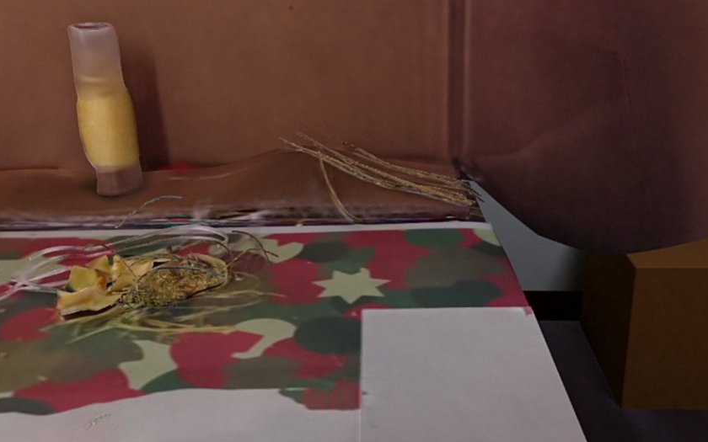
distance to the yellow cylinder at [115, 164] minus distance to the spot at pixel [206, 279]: 5.1 inches.
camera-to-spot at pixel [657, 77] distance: 18.9 inches.
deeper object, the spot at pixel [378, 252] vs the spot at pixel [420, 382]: The spot at pixel [378, 252].
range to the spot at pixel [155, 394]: 12.2 inches.
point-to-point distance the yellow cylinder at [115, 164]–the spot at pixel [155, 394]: 10.0 inches.
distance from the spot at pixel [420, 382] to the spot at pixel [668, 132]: 11.1 inches.
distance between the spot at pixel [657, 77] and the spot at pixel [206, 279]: 12.3 inches.
